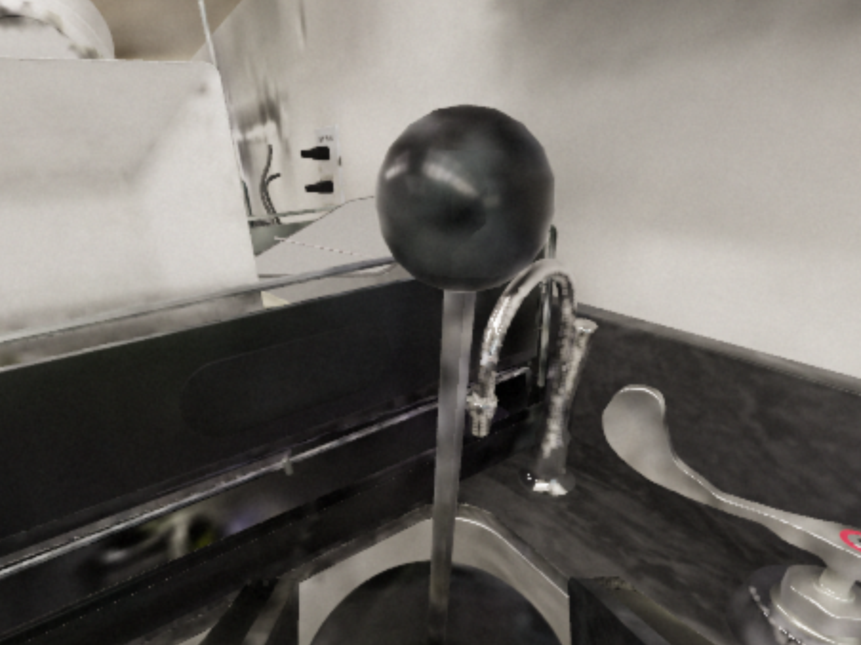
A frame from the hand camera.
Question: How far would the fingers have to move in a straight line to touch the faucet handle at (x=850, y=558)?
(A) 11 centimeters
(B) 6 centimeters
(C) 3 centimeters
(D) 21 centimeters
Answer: (D)

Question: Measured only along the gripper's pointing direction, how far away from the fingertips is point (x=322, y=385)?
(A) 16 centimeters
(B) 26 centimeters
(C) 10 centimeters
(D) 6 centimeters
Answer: (A)

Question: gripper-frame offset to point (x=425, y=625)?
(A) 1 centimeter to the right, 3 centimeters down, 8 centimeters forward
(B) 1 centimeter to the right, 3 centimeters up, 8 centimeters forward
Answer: (A)

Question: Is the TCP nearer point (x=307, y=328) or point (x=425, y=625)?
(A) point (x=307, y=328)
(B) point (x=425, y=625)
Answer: (B)

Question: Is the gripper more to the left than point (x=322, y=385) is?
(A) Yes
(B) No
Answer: (B)

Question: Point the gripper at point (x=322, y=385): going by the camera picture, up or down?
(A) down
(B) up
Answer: (B)

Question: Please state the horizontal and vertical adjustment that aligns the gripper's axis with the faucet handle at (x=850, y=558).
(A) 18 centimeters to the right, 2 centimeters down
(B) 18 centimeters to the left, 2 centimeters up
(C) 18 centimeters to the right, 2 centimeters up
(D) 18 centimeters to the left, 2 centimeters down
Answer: (A)

